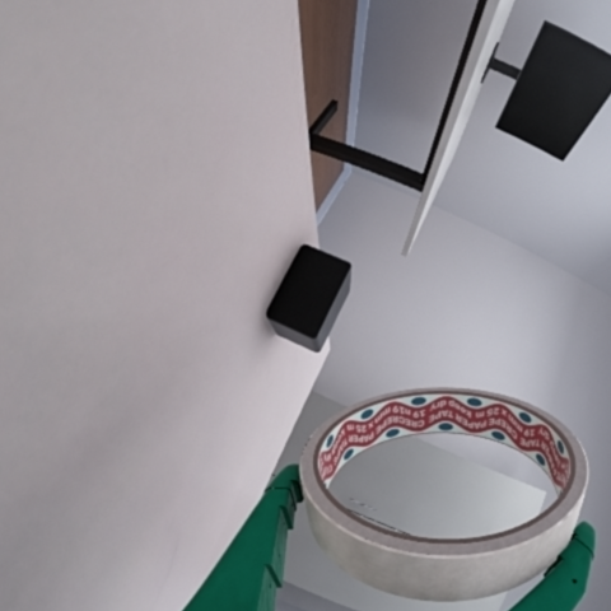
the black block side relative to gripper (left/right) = left
